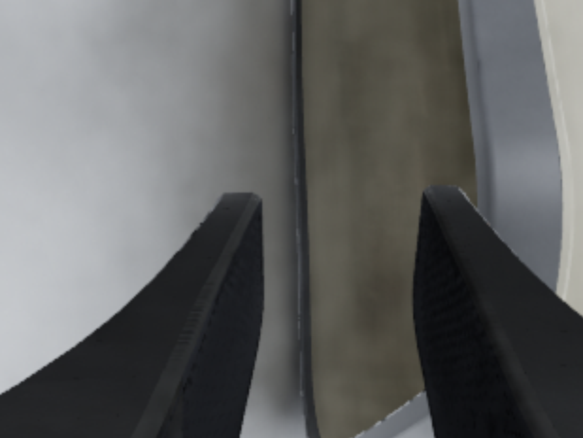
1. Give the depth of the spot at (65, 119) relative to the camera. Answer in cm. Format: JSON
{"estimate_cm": 28.2}
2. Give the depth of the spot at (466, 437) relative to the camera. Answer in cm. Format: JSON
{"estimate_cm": 9.4}
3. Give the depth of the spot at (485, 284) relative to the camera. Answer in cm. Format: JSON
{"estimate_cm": 9.1}
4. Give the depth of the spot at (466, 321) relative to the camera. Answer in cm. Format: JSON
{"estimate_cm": 9.3}
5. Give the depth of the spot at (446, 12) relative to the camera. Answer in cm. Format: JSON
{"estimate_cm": 46.4}
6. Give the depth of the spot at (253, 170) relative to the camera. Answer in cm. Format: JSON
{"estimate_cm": 38.7}
